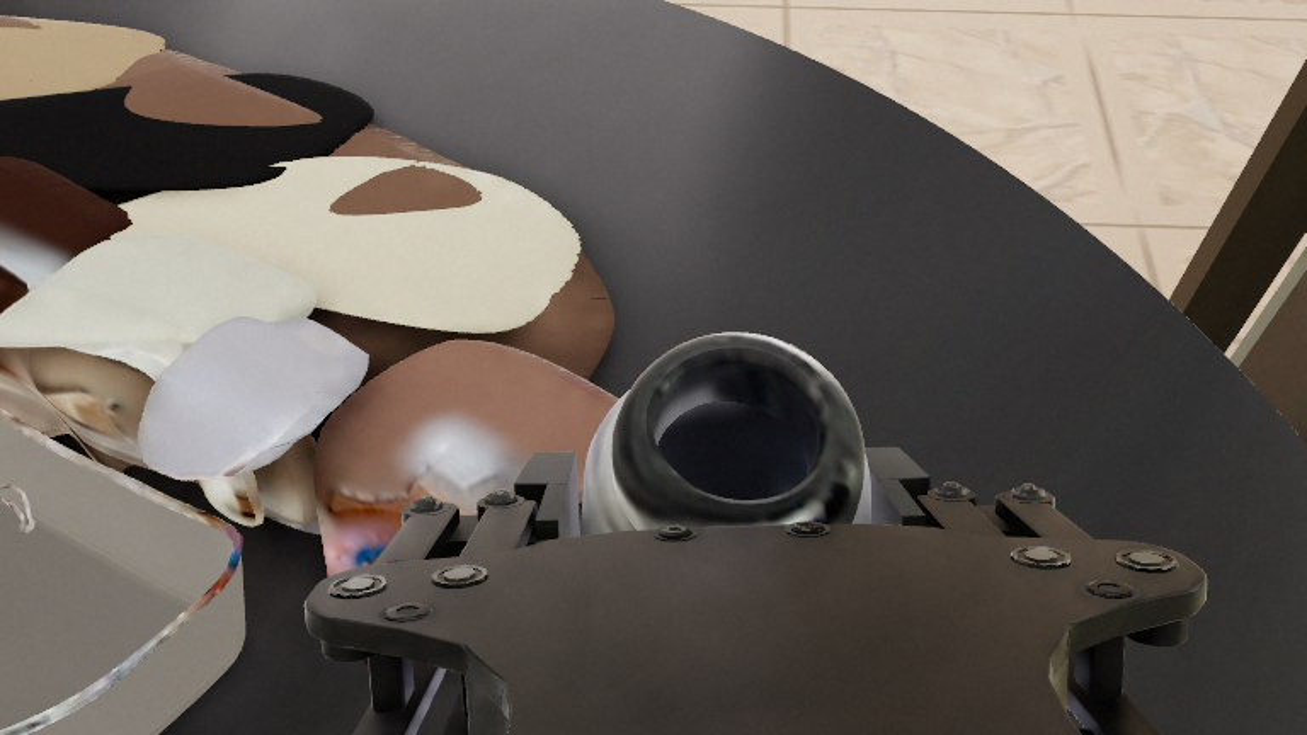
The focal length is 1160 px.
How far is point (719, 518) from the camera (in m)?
0.148
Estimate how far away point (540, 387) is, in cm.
33.2
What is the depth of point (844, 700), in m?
0.090
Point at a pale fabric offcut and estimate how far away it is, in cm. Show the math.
Location: (295, 380)
Endpoints: (158, 472), (319, 324)
Span in the image = sqrt((319 - 158)^2 + (472 - 324)^2) = 219 px
Real span: about 5.7 cm
Depth = focal length * real span / span in the image = 1160 * 5.7 / 219 = 30.2 cm
